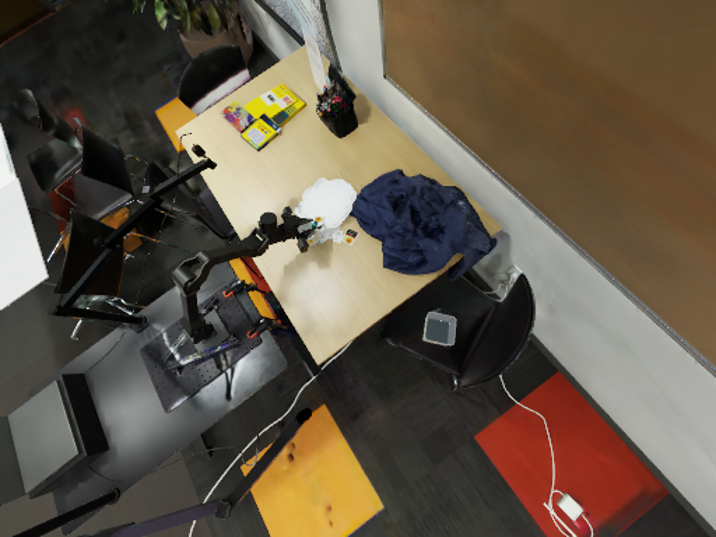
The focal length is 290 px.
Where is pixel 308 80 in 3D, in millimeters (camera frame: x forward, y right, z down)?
(1573, -268, -1015)

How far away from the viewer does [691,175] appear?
0.560 metres

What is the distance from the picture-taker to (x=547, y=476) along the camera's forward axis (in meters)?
1.494

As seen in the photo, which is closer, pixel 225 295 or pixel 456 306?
pixel 225 295

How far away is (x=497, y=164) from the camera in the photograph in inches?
39.58

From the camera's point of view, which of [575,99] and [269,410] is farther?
[269,410]

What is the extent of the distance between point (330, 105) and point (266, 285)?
125.1cm

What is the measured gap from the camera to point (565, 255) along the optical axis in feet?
3.327

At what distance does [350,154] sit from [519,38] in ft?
2.692

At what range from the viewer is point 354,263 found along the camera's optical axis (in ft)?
4.001

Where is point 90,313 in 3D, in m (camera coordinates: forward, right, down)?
(1.057, -0.971, 0.165)

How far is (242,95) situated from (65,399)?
63.65 inches

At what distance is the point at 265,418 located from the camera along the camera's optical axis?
5.884ft

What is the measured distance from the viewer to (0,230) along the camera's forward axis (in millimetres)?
1578

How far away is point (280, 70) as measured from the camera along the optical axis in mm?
1628

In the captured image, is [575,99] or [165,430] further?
[165,430]

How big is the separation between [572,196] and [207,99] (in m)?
2.020
